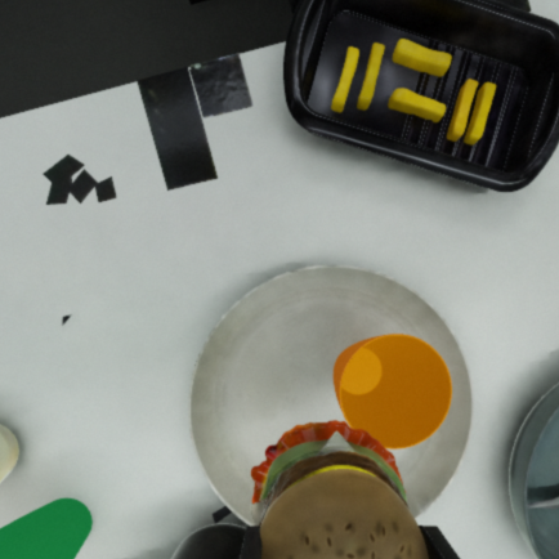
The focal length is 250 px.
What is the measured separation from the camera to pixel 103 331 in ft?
0.81

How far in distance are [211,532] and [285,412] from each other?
12.3 cm

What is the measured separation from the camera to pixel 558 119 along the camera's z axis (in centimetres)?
23.9

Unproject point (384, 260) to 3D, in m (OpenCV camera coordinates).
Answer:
(0.108, -0.010, 0.251)

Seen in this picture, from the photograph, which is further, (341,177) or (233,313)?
(341,177)

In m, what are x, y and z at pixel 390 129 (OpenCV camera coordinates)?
(0.112, -0.135, 0.274)

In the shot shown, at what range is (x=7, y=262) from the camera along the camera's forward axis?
0.26m

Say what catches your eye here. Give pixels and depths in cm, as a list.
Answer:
- hamburger (349, 492): 6.9 cm
- orange cup (390, 401): 19.0 cm

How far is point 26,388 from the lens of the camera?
0.780ft

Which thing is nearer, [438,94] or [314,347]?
[314,347]

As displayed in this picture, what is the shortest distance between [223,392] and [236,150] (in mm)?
236

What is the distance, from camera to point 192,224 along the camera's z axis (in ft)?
0.87

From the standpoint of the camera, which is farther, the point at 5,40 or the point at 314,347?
the point at 5,40

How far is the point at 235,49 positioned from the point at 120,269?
4.188ft

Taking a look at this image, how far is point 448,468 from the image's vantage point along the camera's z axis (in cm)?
17.8

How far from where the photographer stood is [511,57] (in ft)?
0.92

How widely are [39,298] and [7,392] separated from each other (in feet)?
0.32

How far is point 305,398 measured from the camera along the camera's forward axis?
219 millimetres
